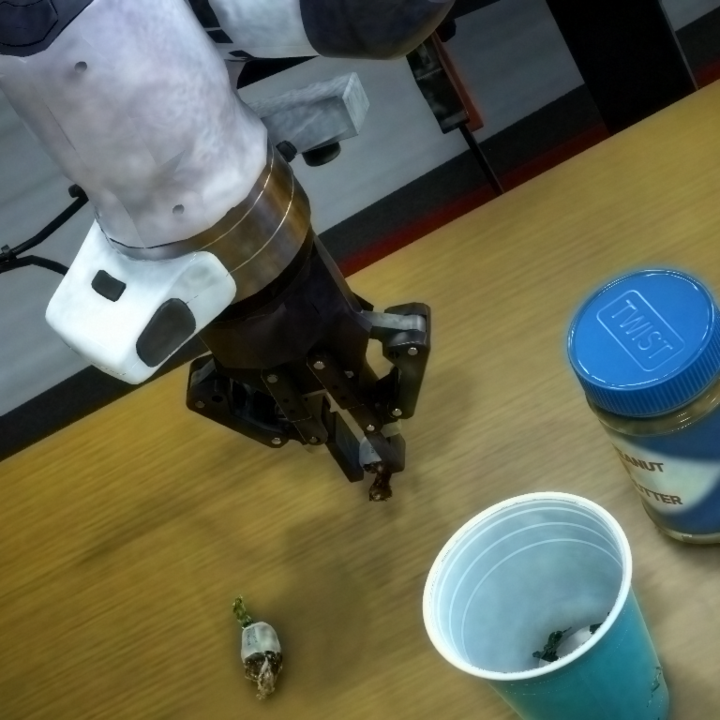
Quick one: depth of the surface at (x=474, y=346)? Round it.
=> about 1.2 metres
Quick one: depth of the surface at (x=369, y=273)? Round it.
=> about 1.3 metres
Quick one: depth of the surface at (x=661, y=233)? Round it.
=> about 1.2 metres
